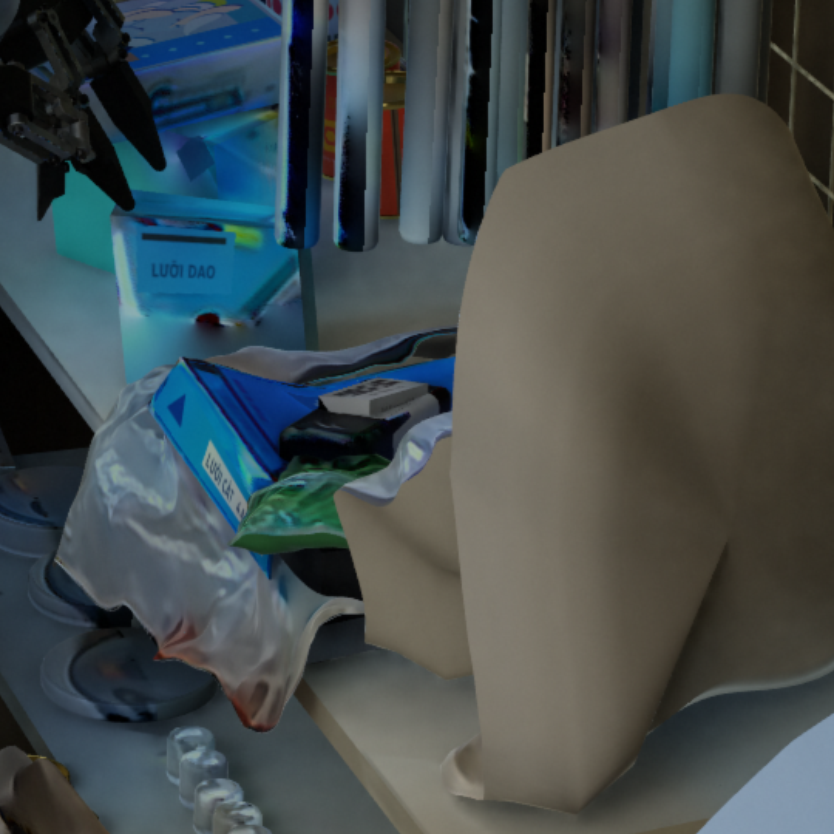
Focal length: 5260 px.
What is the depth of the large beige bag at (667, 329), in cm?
241.5
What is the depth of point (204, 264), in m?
2.798
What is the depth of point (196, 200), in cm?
280.4
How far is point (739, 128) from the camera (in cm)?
237.4
